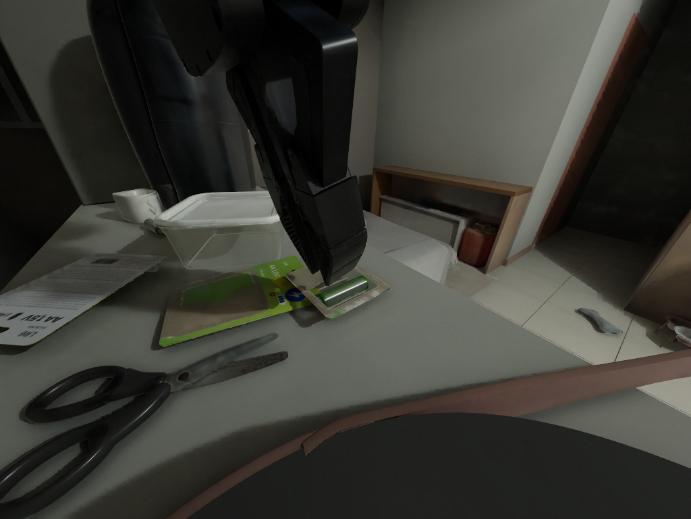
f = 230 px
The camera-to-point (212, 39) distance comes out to 7.2 centimetres.
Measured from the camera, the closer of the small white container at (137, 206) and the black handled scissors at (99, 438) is the black handled scissors.
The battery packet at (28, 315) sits 16.2 centimetres from the camera.
